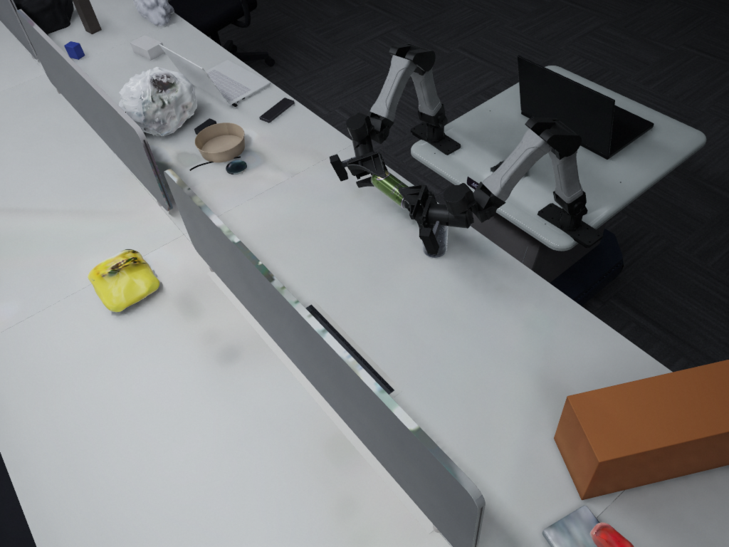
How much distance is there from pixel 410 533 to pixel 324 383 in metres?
0.373

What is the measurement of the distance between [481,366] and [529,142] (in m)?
0.577

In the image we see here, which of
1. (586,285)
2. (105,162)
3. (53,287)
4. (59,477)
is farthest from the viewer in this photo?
(586,285)

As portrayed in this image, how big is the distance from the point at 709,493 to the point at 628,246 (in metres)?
1.670

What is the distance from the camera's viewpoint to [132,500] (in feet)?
4.600

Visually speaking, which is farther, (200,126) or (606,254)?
(606,254)

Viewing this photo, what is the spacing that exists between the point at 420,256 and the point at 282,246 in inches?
16.98

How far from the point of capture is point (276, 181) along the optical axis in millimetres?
2127

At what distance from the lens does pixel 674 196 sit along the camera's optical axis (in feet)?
9.798

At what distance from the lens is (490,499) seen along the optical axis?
52.62 inches

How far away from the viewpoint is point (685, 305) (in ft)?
8.376

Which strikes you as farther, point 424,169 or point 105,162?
point 424,169

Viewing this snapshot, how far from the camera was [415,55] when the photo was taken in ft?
5.871

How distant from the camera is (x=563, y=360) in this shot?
1556 mm

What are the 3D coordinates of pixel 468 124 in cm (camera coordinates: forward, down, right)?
(224.7, -54.5, 38.3)

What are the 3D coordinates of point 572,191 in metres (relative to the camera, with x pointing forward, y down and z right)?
(1.714, -0.230, 0.584)

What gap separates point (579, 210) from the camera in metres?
1.768
